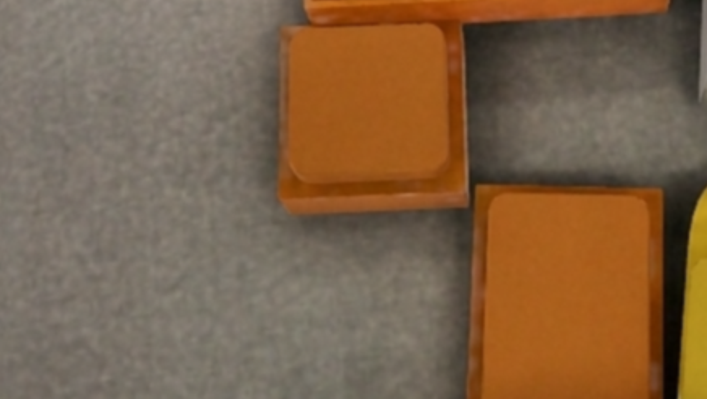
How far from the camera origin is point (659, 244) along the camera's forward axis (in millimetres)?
187

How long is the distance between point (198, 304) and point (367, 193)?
36mm

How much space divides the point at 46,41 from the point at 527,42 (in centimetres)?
8.9

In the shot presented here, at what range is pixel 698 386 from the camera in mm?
167

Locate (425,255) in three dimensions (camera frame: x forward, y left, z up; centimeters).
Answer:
(20.3, -1.3, -1.0)

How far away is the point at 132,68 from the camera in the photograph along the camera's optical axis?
222 mm

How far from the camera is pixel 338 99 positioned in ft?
0.649

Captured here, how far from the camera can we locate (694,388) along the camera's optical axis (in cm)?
16.7

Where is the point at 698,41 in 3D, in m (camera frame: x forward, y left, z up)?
(0.207, -0.063, 0.029)

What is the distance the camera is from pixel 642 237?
183 mm

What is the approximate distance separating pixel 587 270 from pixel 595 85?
41mm

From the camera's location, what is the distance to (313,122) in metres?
0.197

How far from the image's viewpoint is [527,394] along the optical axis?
0.587 feet
